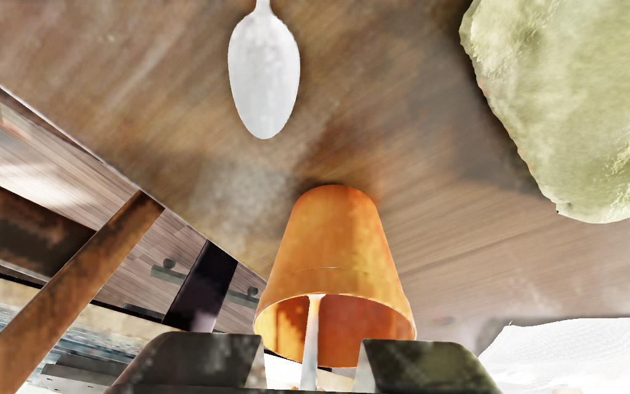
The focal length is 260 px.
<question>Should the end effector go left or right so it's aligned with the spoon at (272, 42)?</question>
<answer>My answer: left.</answer>
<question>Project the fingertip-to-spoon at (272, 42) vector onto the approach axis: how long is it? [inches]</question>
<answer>The spoon at (272, 42): 1.0 inches.</answer>
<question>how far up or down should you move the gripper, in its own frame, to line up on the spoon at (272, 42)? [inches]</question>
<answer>Move 6.8 inches up.</answer>
